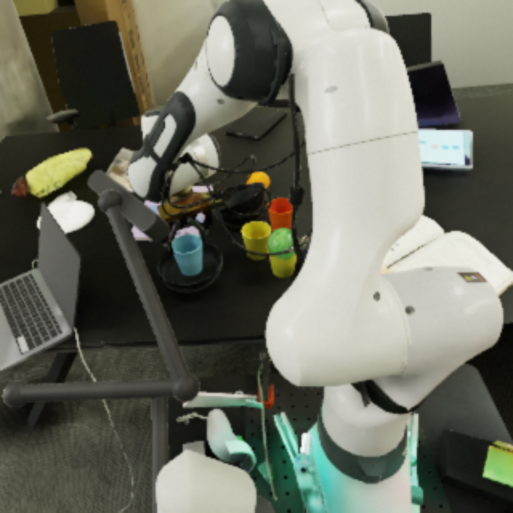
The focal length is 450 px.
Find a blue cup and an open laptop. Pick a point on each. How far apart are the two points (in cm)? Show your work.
Blue cup: at (183, 244), depth ≈ 113.4 cm
Open laptop: at (45, 318), depth ≈ 109.1 cm
Difference in the image plane ≈ 37.9 cm
Depth difference = 113.4 - 109.1 = 4.3 cm
Total distance = √(difference in the image plane² + depth difference²) = √(37.9² + 4.3²) = 38.1 cm
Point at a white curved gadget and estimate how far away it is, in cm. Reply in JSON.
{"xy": [222, 444], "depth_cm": 73.1}
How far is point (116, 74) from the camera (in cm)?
244.2
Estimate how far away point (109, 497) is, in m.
1.47
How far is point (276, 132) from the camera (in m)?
1.79
